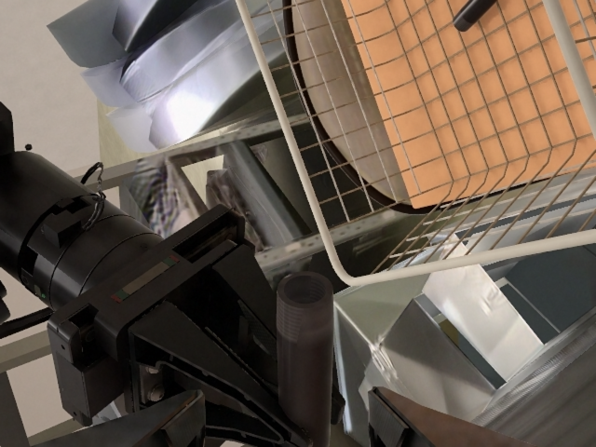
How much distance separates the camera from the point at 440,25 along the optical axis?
775mm

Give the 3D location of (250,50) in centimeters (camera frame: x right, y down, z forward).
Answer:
(-13.4, -48.3, 198.6)

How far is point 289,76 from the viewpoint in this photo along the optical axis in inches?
76.53

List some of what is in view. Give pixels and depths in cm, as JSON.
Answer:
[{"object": "grey-white metal duct", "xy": [496, 331], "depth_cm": 87.6}, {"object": "white wire basket", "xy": [562, 30], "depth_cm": 45.6}]

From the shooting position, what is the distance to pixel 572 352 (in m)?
0.900

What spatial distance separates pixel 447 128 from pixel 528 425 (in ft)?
1.119

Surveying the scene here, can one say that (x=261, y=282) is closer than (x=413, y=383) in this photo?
Yes

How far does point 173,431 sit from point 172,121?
1.982 m

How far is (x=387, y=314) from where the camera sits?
118.7cm

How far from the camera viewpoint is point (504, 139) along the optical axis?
2.451ft

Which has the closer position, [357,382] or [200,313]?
[200,313]

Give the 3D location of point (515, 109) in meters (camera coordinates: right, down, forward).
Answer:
(0.221, -0.116, 0.721)

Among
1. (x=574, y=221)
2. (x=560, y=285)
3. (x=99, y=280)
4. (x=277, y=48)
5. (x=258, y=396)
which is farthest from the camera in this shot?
(x=277, y=48)

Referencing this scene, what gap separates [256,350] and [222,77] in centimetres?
174.6

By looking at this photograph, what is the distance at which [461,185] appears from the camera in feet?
2.719

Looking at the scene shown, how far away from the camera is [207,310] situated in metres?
0.321

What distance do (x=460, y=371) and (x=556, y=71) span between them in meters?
0.439

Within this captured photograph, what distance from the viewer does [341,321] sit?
1197 millimetres
